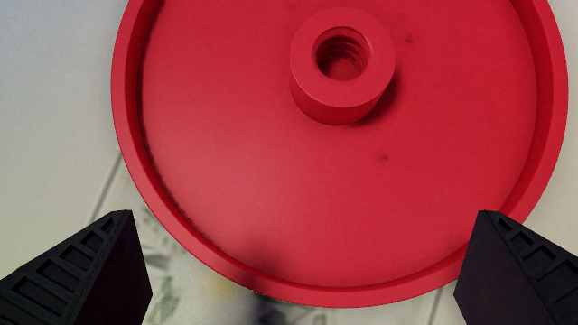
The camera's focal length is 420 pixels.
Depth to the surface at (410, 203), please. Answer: 7.3 in
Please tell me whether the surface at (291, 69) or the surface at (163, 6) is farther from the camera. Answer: the surface at (163, 6)
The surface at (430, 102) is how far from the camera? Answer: 7.6 in
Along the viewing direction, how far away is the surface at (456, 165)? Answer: 7.4 in
